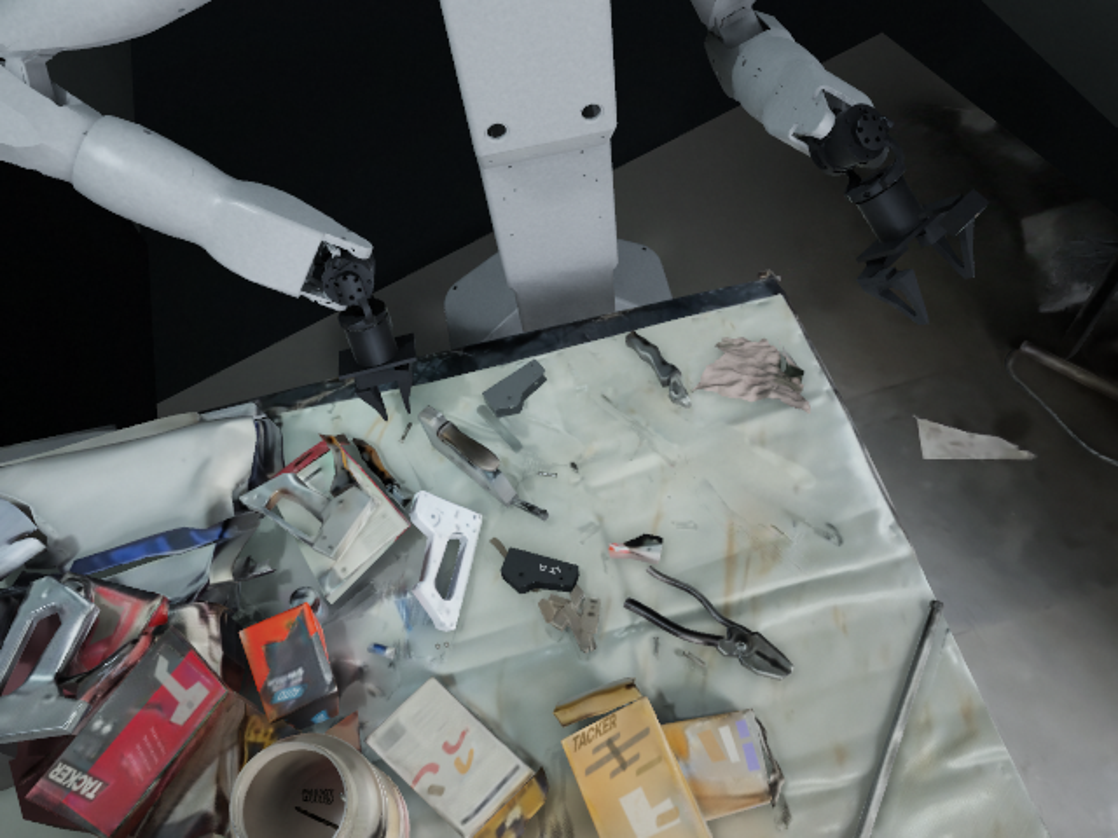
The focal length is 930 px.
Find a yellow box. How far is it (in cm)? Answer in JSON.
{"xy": [628, 744], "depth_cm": 102.2}
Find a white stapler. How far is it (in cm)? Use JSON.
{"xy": [439, 524], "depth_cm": 118.6}
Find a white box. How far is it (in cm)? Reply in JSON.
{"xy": [472, 786], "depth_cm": 104.1}
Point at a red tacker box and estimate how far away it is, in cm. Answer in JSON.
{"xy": [158, 732], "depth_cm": 97.4}
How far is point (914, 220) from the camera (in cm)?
102.2
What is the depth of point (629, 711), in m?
1.036
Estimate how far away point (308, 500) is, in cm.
120.8
